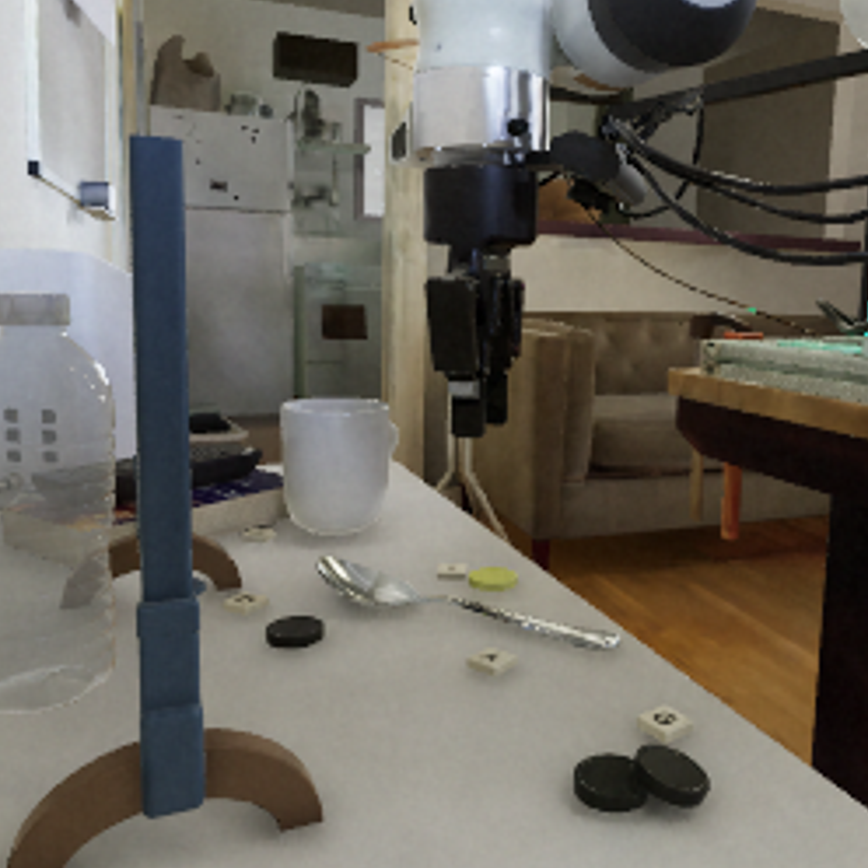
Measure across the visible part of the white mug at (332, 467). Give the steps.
Real span ≈ 7.8 cm
Edge pixels: (283, 467), (387, 467)
Apparent span = 387 - 283 = 104 px
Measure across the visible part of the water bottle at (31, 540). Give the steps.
Real span ≈ 17.4 cm
Edge pixels: (31, 325), (31, 714)
Apparent span = 714 - 325 = 389 px
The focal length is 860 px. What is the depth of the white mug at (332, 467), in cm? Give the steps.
Depth = focal length × real span / apparent span = 860 × 7.8 / 104 = 64.5 cm
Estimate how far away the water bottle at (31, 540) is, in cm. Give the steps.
Depth = focal length × real span / apparent span = 860 × 17.4 / 389 = 38.5 cm
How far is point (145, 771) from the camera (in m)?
0.288
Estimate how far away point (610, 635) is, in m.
0.492
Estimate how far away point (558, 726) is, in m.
0.397
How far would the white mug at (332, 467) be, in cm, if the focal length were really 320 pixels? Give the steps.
Depth = focal length × real span / apparent span = 320 × 7.8 / 104 = 24.0 cm
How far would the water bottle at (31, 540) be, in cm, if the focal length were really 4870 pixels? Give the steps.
Depth = focal length × real span / apparent span = 4870 × 17.4 / 389 = 217.8 cm
